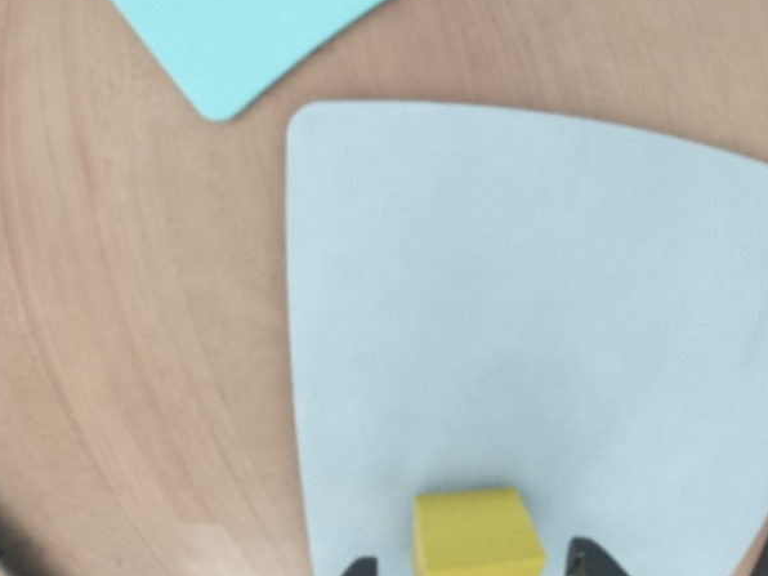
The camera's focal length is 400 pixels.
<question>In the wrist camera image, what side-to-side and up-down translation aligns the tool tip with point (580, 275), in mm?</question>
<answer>right 25 / up 63</answer>
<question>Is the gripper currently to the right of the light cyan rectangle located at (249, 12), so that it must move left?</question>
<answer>yes</answer>
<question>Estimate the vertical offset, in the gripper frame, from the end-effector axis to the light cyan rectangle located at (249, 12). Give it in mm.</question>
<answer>up 118</answer>
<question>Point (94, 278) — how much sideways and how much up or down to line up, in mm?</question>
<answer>left 84 / up 62</answer>
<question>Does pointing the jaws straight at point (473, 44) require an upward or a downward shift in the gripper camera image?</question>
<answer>up</answer>
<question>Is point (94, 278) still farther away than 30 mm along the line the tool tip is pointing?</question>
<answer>no</answer>
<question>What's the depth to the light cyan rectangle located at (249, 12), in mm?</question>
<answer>66</answer>
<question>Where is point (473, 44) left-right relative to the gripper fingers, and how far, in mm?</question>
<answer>right 4</answer>
